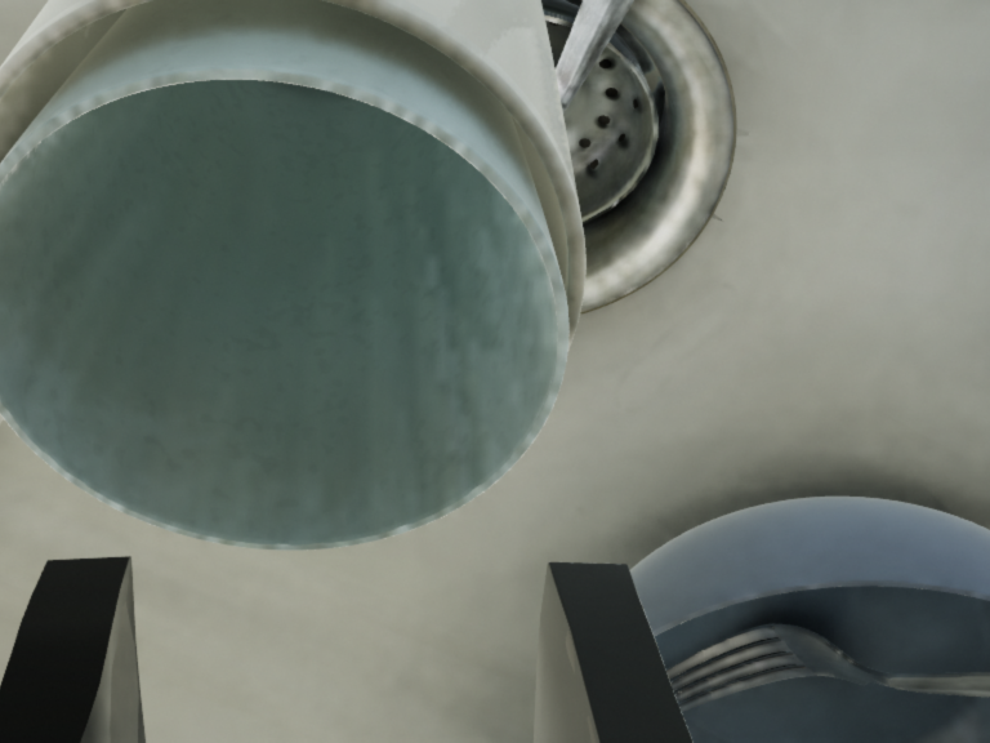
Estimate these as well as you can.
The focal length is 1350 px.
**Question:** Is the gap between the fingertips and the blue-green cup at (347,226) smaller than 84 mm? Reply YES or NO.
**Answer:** NO.

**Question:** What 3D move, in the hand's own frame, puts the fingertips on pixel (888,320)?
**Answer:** 150 mm to the right / 70 mm down / 235 mm forward.

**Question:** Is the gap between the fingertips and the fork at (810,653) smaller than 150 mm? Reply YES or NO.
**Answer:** NO.

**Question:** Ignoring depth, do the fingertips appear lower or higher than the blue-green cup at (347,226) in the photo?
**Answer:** Lower.

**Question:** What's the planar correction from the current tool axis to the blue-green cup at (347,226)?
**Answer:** 3 mm to the right / 18 mm down.

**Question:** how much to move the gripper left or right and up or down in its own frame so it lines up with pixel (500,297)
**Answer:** 28 mm to the right / 12 mm down.

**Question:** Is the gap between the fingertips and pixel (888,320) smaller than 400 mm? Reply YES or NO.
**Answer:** YES.

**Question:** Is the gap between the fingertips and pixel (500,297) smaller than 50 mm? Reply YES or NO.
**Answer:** NO.

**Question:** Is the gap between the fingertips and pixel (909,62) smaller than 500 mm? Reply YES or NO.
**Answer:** YES.

